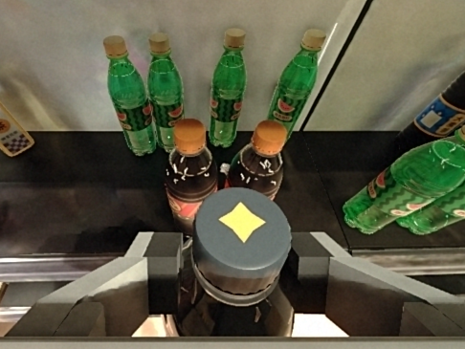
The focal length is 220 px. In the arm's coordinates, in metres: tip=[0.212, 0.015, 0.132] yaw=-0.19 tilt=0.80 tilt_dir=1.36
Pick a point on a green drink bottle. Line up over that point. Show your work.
Green drink bottle: pixel (369, 209)
Spot straight below the gripper: (220, 269)
Gap right in the image ~ 0.252 m
Gap up in the image ~ 0.122 m
Image right, in the arm's axes = (cos(yaw), sin(yaw)) = (cos(-0.19), sin(-0.19)) = (0.982, -0.189)
Image up, in the arm's axes = (-sin(yaw), cos(yaw)) = (0.189, 0.982)
Move = gap right * image right + gap up * image up = 0.252 * (0.982, -0.189) + 0.122 * (0.189, 0.982) = (0.271, 0.072) m
Target = tip + move = (0.212, 0.015) + (0.271, 0.072) = (0.483, 0.087) m
Distance to move = sqrt(0.271**2 + 0.072**2) = 0.280 m
Lined up already (within 0.02 m)? 0.280 >= 0.02, so no
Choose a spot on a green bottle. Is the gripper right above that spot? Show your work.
Green bottle: pixel (297, 72)
Spot straight below the gripper: (220, 269)
Gap right in the image ~ 0.146 m
Gap up in the image ~ 0.307 m
Image right, in the arm's axes = (cos(yaw), sin(yaw)) = (cos(-0.19), sin(-0.19)) = (0.982, -0.189)
Image up, in the arm's axes = (-sin(yaw), cos(yaw)) = (0.189, 0.982)
Move = gap right * image right + gap up * image up = 0.146 * (0.982, -0.189) + 0.307 * (0.189, 0.982) = (0.201, 0.274) m
Target = tip + move = (0.212, 0.015) + (0.201, 0.274) = (0.413, 0.289) m
Distance to move = sqrt(0.201**2 + 0.274**2) = 0.340 m
Lined up (within 0.02 m)? 0.340 >= 0.02, so no
